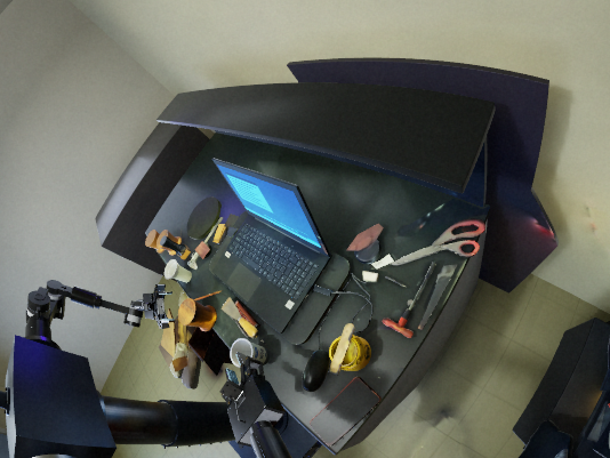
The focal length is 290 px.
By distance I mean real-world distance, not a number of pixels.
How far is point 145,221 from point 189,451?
160.9 cm

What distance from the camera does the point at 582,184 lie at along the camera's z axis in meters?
0.485

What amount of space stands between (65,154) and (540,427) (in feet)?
9.330

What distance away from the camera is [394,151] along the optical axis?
411 millimetres

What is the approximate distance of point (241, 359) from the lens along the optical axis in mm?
538

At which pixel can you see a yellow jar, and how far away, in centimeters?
(361,348), 55.4 centimeters

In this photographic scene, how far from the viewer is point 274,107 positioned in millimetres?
648

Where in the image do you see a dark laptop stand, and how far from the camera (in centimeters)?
(301, 326), 69.0 centimeters

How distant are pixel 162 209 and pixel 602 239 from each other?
74.74 inches

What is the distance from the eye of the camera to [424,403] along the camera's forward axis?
3.413ft

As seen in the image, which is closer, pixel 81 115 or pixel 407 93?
pixel 407 93

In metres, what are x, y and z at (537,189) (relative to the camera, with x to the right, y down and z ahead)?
(0.681, -0.119, 0.637)

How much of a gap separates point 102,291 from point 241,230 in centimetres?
199.4

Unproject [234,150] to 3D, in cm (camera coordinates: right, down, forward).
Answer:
(-32.9, -37.2, 128.0)

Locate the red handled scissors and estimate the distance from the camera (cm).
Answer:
[411,257], 64.4 cm

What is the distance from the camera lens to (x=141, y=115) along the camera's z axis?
1.816 m

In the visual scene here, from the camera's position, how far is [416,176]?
0.387 metres

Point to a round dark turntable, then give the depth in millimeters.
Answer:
(203, 225), 1093 millimeters

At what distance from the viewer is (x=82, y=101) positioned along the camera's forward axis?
1.449m

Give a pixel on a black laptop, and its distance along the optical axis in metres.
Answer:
(271, 232), 0.864 metres

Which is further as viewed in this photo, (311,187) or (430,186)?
(311,187)

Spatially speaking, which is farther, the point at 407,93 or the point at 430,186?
the point at 430,186
